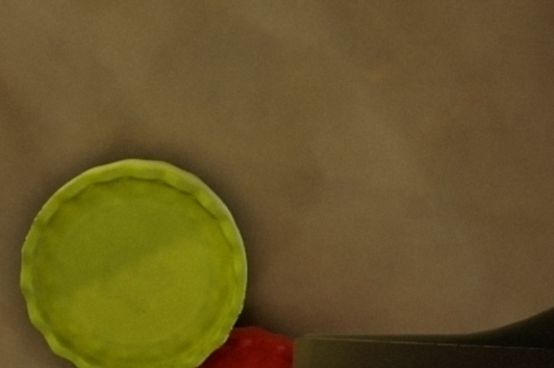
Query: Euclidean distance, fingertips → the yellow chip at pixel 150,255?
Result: approximately 1.8 cm
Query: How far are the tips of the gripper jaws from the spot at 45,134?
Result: approximately 4.2 cm
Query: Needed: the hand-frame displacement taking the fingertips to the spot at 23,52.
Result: 1.7 cm left, 2.6 cm up, 4.1 cm forward
